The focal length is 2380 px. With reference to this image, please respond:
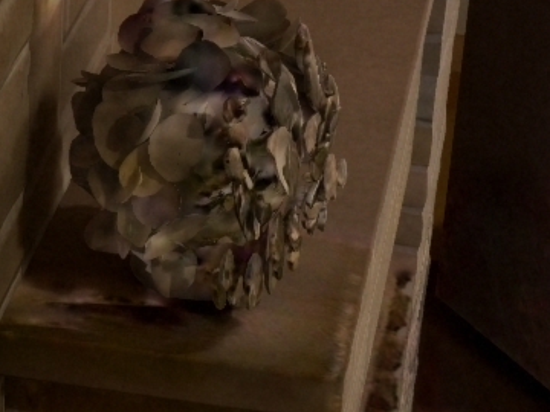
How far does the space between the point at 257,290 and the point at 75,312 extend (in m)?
0.138

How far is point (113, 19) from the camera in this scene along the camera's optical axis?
2.055 meters

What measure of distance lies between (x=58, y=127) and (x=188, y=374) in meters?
0.262

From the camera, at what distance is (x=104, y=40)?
2.022 m

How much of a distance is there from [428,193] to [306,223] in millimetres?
1576

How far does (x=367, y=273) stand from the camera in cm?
184.6

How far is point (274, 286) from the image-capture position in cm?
175.7

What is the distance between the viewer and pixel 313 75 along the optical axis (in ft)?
5.625

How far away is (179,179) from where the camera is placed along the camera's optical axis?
1663 millimetres

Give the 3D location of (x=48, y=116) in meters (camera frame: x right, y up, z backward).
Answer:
(-0.173, 0.068, -1.815)

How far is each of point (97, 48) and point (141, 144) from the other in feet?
1.036

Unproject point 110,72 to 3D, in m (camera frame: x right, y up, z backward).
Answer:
(-0.121, 0.098, -1.751)

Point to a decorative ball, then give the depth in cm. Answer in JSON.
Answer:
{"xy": [225, 138], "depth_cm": 168.7}

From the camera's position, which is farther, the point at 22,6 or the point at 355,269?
the point at 355,269

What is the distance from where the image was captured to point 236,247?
5.803 ft

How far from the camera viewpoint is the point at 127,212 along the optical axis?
1.699 meters

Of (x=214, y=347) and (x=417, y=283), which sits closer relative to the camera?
(x=214, y=347)

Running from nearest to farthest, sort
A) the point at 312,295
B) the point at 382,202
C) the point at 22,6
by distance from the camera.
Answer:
the point at 22,6 < the point at 312,295 < the point at 382,202
